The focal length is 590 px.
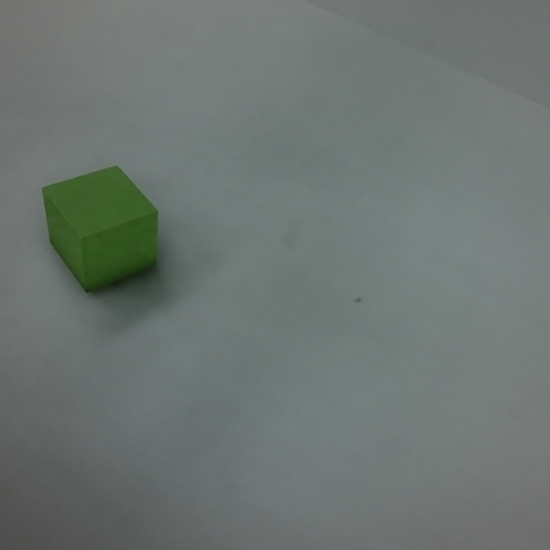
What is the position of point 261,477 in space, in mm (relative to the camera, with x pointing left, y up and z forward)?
(5, -71, 207)

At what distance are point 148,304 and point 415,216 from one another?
6.09 inches

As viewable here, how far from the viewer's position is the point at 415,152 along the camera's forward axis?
36.5 cm

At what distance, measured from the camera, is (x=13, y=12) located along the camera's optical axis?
0.40m

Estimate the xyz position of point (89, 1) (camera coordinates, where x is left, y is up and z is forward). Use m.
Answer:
(0.135, 0.198, 0.428)

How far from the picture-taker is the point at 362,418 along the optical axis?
22.9 centimetres

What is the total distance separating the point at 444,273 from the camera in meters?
0.29

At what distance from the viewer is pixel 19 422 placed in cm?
20.5

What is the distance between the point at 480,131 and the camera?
396mm

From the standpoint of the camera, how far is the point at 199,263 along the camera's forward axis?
271mm

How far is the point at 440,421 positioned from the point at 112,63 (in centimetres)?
29.3

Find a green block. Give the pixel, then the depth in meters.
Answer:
(110, 236), 0.234 meters

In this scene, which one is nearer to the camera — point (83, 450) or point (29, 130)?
point (83, 450)

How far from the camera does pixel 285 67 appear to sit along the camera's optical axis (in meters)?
0.41

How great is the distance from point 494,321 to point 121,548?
0.19 metres

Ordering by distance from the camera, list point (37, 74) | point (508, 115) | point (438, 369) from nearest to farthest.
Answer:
point (438, 369), point (37, 74), point (508, 115)

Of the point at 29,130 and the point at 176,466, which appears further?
the point at 29,130

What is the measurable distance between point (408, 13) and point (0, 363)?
0.47 meters
